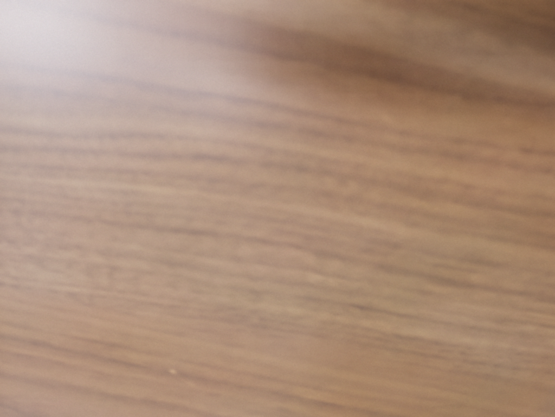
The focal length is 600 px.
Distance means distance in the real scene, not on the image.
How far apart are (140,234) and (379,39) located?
0.319 feet

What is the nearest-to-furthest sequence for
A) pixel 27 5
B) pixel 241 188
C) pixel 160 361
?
pixel 27 5
pixel 241 188
pixel 160 361

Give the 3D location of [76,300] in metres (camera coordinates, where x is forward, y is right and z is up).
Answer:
(0.206, -0.070, -0.032)

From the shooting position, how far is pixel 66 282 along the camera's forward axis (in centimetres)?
20.3

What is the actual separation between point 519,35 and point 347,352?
121 millimetres

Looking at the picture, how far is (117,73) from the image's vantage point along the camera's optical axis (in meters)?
0.174

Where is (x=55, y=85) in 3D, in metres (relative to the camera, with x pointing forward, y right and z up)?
(0.175, -0.065, 0.036)

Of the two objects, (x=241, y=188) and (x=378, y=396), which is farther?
(x=378, y=396)

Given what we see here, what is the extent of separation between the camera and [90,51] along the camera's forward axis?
0.171 m

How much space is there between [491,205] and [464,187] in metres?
0.012

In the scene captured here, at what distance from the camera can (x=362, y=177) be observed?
19.1 centimetres

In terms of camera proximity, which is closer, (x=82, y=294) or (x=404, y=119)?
(x=404, y=119)

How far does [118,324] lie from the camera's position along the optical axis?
0.211 m

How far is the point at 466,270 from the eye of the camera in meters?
0.206

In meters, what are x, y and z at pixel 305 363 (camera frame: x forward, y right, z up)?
(0.221, 0.010, -0.057)

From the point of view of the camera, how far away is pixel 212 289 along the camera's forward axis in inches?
8.11

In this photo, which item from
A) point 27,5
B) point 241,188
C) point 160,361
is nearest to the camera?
point 27,5

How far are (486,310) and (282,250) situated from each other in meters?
0.078

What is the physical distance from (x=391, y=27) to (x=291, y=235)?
0.072 metres

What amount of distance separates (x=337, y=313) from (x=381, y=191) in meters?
0.048

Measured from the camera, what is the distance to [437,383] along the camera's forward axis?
227mm

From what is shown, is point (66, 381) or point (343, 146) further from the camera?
point (66, 381)

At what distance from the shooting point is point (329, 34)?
0.564ft
